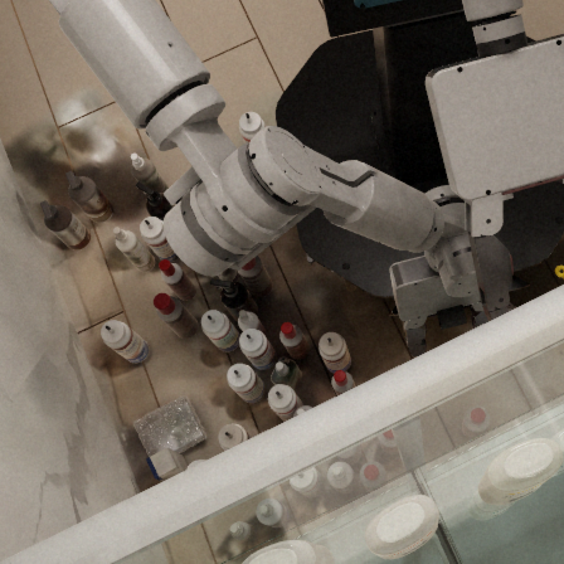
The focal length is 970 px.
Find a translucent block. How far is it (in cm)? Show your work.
Position in the image: (181, 418)
Endpoints: (142, 443), (197, 415)
Apparent size = sqrt((197 - 142)**2 + (443 - 415)**2) = 62 px
True size ~ 11.4 cm
Distance = focal length * true size / apparent size = 970 * 11.4 / 62 = 178.4 cm
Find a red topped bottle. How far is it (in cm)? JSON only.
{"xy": [179, 322], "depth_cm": 182.1}
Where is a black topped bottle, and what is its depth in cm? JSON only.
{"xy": [57, 223], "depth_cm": 187.4}
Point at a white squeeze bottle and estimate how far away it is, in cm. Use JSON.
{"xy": [263, 363], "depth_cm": 184.4}
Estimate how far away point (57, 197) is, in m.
2.040
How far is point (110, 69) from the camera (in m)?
0.941
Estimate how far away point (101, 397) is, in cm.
188.6
